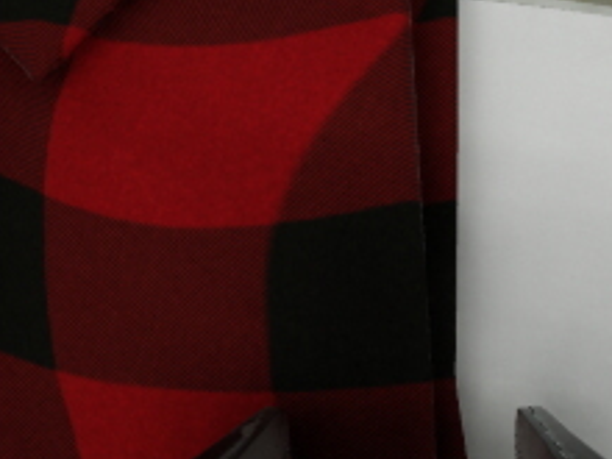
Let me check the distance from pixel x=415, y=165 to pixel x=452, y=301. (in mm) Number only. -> 31
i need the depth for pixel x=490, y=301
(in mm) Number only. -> 158
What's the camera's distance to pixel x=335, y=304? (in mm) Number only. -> 148
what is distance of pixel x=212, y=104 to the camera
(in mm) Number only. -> 156
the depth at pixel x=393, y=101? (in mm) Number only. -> 147
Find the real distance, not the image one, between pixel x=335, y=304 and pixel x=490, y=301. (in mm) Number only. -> 37
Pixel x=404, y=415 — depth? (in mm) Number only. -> 145
